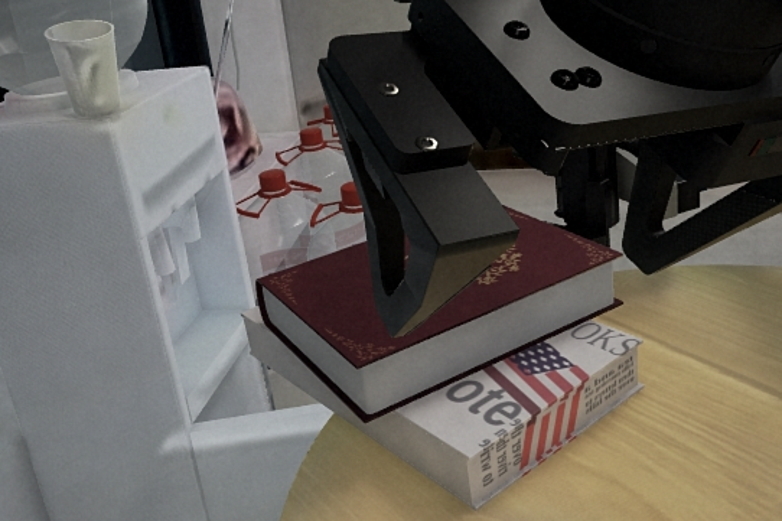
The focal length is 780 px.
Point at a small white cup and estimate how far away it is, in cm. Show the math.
Position in the image: (98, 72)
Opposite edges: (78, 20), (87, 116)
Apparent size = sqrt((87 - 78)^2 + (116 - 20)^2) = 96 px
Real size: about 12.0 cm
Distance from the camera = focal length * real size / apparent size = 780 * 12.0 / 96 = 97.5 cm
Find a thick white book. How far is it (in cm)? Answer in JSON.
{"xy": [512, 435], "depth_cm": 47.0}
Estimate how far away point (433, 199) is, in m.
0.168
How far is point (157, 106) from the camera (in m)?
1.057
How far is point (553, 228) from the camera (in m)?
0.618
